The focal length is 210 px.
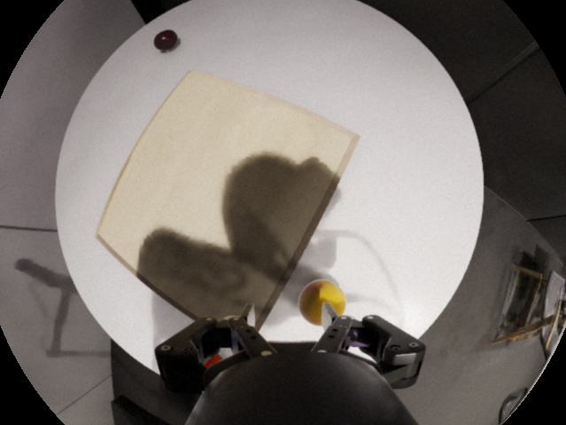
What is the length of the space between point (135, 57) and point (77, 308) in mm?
1196

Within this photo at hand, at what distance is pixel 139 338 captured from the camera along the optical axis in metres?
0.264

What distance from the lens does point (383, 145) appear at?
0.295 m

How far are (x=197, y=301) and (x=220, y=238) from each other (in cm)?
8.4

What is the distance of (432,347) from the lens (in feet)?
3.063

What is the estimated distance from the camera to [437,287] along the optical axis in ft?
0.885

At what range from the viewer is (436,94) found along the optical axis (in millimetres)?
308

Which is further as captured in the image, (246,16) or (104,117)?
(246,16)

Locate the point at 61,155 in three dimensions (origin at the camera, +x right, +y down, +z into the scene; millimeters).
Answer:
(-563, -144, 305)

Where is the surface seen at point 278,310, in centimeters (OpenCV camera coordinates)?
(-0.6, 13.5, 27.1)

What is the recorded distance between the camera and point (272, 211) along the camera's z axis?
9.15 inches

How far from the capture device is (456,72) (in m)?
0.471

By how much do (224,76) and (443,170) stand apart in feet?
1.386

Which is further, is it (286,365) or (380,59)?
(380,59)

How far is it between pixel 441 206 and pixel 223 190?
13.35 inches

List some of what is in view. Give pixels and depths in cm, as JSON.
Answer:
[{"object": "wooden tray", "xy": [242, 207], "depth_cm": 23.3}, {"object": "dark purple fruit", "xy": [166, 38], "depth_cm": 28.3}]

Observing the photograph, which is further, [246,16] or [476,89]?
[476,89]

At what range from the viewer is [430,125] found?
11.79 inches
